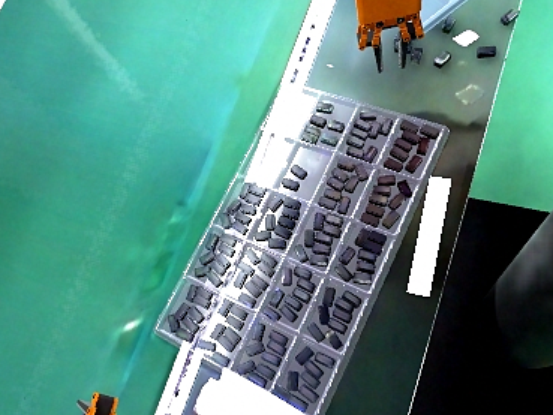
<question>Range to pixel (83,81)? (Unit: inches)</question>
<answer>41.7 in</answer>
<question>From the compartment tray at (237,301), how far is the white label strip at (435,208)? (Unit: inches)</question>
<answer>13.1 in</answer>
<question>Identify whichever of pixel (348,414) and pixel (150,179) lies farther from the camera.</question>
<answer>pixel (150,179)</answer>
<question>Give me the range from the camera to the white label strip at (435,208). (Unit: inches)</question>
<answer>32.1 in</answer>
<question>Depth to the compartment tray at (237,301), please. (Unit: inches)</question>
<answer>31.9 in</answer>
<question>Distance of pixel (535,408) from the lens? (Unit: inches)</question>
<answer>38.7 in</answer>
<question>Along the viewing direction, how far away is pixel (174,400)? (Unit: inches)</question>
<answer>30.9 in</answer>
